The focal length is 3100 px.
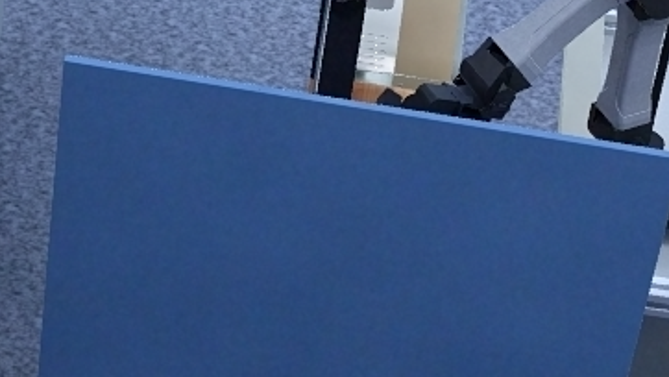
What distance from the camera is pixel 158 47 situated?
17.601 feet

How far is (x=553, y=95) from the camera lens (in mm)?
5397

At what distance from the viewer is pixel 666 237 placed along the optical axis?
4387 millimetres

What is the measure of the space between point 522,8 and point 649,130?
1331mm

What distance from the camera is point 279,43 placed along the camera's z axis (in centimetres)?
541.4

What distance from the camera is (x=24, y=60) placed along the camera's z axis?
5.294m

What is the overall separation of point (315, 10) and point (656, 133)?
3.634 ft

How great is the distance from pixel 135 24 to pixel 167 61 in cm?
11.2

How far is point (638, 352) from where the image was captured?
178.92 inches

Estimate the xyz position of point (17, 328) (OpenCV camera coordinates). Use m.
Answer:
(-0.490, 0.216, 4.795)

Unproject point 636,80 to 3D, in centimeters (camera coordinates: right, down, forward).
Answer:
(40.9, -14.6, 420.4)

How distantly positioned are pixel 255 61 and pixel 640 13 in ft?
4.505

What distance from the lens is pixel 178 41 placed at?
538.3cm

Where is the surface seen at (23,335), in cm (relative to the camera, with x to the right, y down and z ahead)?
(-48.0, 22.6, 478.4)

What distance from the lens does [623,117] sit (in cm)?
423.2

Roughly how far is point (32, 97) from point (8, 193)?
9.90 inches

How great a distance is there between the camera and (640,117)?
4245 millimetres
